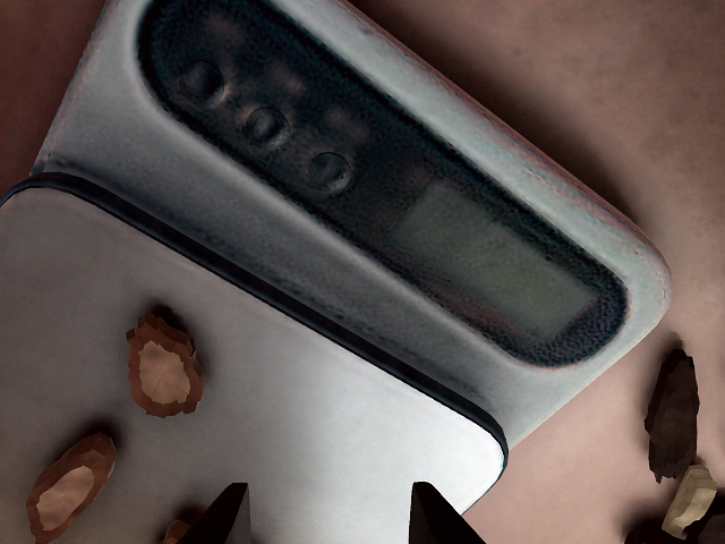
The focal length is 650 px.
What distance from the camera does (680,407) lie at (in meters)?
0.172

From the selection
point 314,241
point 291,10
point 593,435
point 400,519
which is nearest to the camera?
point 291,10

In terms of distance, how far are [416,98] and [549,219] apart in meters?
0.039

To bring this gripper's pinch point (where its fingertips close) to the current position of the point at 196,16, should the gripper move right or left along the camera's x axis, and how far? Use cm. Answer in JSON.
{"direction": "left", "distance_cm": 2.6}

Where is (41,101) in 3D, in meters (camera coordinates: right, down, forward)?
(-0.073, -0.039, 0.147)

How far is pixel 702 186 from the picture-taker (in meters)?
0.150

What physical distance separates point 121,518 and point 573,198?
137mm

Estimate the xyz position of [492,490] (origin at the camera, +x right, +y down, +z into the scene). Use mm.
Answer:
(40, 67, 200)

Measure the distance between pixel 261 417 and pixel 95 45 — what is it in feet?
0.282

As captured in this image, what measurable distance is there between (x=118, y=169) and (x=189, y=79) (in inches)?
1.03

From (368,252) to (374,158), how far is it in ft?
0.071

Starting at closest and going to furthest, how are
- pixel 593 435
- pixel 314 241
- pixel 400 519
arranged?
pixel 314 241, pixel 400 519, pixel 593 435

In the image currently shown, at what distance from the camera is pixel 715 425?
0.184 meters

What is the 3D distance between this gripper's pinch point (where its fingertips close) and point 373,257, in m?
0.055

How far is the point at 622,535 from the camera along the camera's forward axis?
0.681ft

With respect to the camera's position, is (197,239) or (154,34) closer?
(154,34)

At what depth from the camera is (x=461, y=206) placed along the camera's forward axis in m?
0.137

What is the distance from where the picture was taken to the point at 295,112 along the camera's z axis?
0.129 meters

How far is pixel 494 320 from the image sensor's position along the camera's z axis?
5.93 inches

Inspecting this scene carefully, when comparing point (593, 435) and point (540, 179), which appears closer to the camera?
point (540, 179)

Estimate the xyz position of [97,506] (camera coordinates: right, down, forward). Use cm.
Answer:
(-6.8, 6.0, 16.6)

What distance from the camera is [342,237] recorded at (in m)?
0.142

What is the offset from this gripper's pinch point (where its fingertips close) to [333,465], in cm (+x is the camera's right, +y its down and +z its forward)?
(-0.1, 0.5, 4.5)

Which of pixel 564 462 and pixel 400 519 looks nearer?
pixel 400 519

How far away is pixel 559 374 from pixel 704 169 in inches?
2.28

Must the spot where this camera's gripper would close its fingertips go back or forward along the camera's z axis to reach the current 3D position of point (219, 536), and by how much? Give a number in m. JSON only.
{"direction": "back", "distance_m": 0.026}

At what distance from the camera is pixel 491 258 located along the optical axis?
0.143 m
